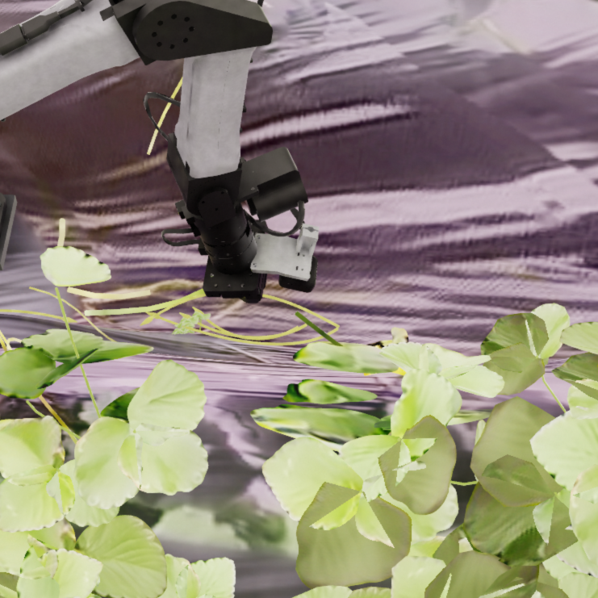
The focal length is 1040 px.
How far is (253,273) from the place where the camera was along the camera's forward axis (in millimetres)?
1205

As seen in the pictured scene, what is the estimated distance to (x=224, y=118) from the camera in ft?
3.26

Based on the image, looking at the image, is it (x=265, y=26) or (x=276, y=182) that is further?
(x=276, y=182)

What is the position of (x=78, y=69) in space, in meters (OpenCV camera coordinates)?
(-0.186, -0.194, 0.875)

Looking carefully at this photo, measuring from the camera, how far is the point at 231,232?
1.15m

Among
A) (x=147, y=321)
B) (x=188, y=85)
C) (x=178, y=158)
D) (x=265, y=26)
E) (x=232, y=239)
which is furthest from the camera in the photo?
(x=147, y=321)

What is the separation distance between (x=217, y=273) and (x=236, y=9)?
408 mm

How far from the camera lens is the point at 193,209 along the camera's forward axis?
3.545ft

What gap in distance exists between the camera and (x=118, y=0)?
888 millimetres

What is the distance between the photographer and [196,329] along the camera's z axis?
1.32 meters

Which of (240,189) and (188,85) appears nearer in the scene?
(188,85)

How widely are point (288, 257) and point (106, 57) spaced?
0.40m

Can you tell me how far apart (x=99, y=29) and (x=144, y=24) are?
3.9 centimetres

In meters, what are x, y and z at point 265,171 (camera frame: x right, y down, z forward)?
(-0.037, -0.138, 1.121)

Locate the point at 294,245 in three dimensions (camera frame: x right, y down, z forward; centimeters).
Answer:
(-0.5, -6.2, 121.4)

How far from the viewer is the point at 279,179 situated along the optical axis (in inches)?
44.11

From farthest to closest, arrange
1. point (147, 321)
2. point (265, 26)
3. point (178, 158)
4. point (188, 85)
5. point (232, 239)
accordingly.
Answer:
point (147, 321), point (232, 239), point (178, 158), point (188, 85), point (265, 26)

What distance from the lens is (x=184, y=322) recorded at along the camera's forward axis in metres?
1.32

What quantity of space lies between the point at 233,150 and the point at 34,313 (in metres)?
0.46

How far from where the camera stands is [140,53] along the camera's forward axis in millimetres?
873

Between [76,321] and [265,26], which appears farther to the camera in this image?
[76,321]

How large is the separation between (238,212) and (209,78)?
22.7 cm

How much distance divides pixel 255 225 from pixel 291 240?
5.6 cm
